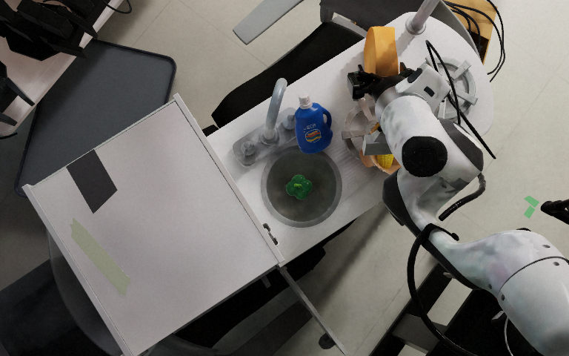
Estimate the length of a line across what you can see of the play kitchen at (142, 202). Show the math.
True size ≈ 28.0 cm
Opposite edges: (105, 141), (208, 309)
Size in the image = sqrt((208 - 105)^2 + (309 - 141)^2) = 197 px
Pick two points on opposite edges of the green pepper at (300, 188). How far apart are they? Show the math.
True size ≈ 4.4 cm
Opposite edges: (290, 181), (307, 194)
Size in the image = sqrt((307 - 290)^2 + (194 - 181)^2) = 21 px
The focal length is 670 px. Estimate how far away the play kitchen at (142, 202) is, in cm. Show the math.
Depth = focal length * true size / size in the image = 670 * 28.0 / 197 = 95.2 cm
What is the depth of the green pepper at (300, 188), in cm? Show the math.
Depth = focal length * true size / size in the image = 670 * 4.4 / 21 = 140.4 cm
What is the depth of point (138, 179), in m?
0.954
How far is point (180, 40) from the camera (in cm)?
228.0
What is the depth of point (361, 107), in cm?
134.8
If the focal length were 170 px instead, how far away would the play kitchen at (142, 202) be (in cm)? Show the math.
Depth = focal length * true size / size in the image = 170 * 28.0 / 197 = 24.2 cm
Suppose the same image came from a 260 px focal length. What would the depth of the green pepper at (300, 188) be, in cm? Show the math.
Depth = focal length * true size / size in the image = 260 * 4.4 / 21 = 54.5 cm
